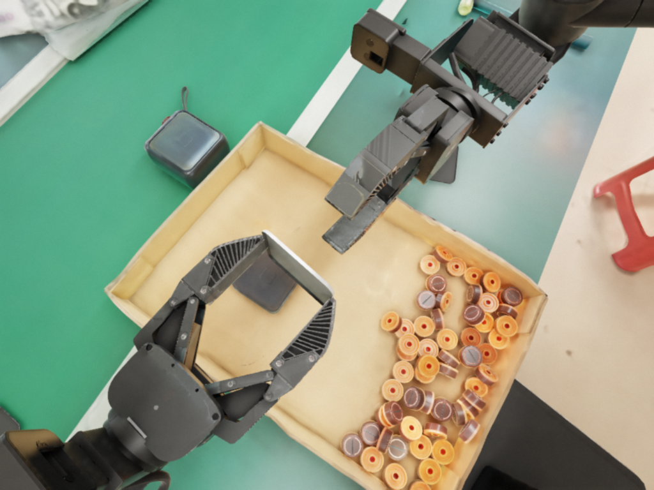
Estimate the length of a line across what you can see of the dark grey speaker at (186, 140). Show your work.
Real size ~ 9.3 cm
Edges: (160, 168), (204, 121)
Size in pixels = sqrt((204 - 160)**2 + (168 - 121)**2) = 64 px
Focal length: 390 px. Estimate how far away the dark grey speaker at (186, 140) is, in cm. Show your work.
Distance from the camera = focal length * real size / size in pixels = 390 * 9.3 / 64 = 56.7 cm
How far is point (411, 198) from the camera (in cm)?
58.4
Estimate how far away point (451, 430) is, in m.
0.478
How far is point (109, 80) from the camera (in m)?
0.641
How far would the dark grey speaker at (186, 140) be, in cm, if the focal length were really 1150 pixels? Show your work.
Distance from the camera = focal length * real size / size in pixels = 1150 * 9.3 / 64 = 167.1 cm
